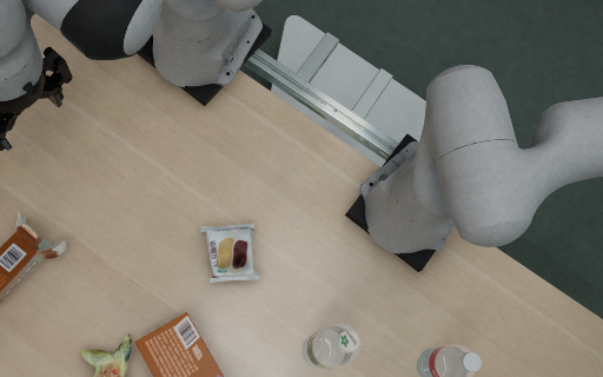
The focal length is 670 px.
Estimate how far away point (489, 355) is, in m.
1.199
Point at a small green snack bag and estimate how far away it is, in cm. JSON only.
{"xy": [119, 368], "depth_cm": 106.7}
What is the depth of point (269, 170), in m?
1.231
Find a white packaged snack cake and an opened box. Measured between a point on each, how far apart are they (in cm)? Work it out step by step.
White packaged snack cake: pixel (233, 240), depth ≈ 114.8 cm
Opened box: pixel (18, 262), depth ≈ 105.8 cm
Gap across the image ≈ 33.4 cm
Depth gap = 114.8 - 105.8 = 9.0 cm
Distance = √(gap across the image² + depth gap²) = √(33.4² + 9.0²) = 34.6 cm
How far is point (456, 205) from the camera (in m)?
0.876
